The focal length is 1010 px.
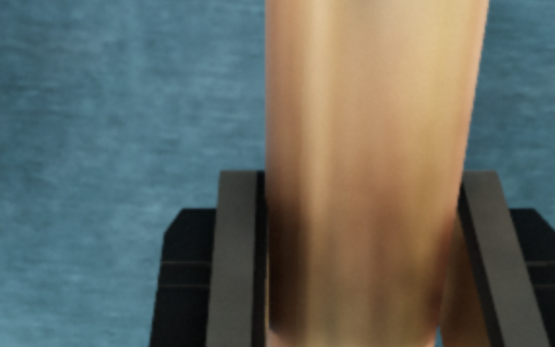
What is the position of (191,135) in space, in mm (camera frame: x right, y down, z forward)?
(-21, -9, 248)

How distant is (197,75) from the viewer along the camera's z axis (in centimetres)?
23.7

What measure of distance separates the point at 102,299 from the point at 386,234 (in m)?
0.18

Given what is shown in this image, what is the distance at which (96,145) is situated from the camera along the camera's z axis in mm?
251

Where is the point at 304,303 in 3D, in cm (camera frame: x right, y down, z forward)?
(0.4, 1.7, 13.1)

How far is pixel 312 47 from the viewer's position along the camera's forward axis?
10.6 cm

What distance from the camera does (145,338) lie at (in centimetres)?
29.7

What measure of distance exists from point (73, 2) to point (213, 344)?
0.433 feet

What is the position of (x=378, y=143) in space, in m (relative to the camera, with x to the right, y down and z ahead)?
(0.011, -0.003, 0.111)

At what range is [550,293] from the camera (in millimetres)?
124

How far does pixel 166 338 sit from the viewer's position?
0.12 metres

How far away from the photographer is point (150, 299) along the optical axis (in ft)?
0.94

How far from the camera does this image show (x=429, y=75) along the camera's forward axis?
10.7 centimetres

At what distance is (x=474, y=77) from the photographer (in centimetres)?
11.4
